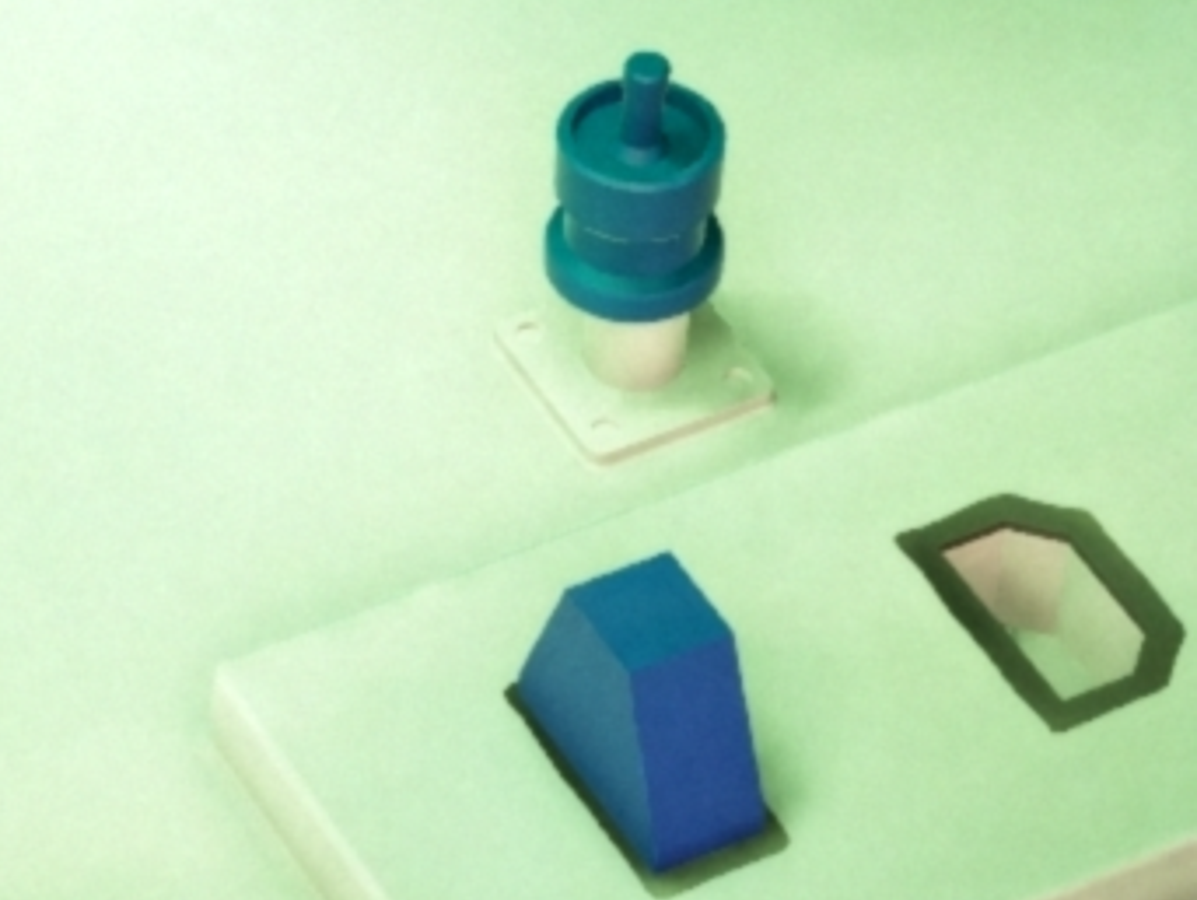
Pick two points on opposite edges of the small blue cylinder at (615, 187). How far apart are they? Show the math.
True size ≈ 1.3 cm
Endpoints: (553, 186), (720, 191)
Size in pixels = √((720 − 553)² + (191 − 186)²) = 167 px
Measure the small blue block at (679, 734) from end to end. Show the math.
True size ≈ 2.4 cm
Endpoints: (570, 588), (755, 835)
Size in pixels = √((755 − 570)² + (835 − 588)²) = 309 px
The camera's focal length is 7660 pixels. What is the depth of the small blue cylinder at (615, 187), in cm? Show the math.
Depth = focal length × true size ÷ size in pixels = 7660 × 1.3 ÷ 167 = 59.6 cm
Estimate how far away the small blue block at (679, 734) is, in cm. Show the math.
Depth = focal length × true size ÷ size in pixels = 7660 × 2.4 ÷ 309 = 59.5 cm
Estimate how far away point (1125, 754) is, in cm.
58.6
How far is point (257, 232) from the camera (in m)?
0.640
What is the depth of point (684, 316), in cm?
62.1
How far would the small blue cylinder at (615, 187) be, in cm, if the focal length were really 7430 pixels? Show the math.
Depth = focal length × true size ÷ size in pixels = 7430 × 1.3 ÷ 167 = 57.8 cm
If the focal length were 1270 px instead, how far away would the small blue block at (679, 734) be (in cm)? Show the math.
Depth = focal length × true size ÷ size in pixels = 1270 × 2.4 ÷ 309 = 9.9 cm
